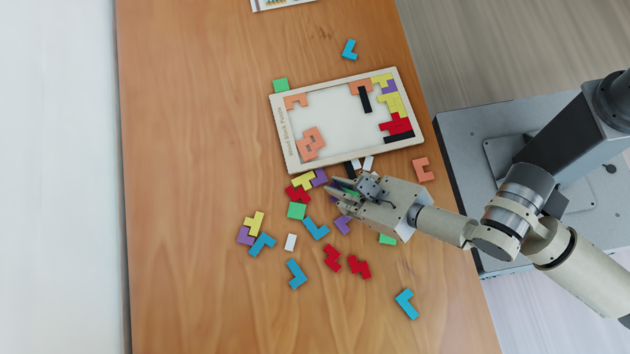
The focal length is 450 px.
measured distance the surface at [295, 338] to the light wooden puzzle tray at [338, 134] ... 379 millimetres
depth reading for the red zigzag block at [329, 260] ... 789 millimetres
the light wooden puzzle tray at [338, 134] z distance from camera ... 872 millimetres
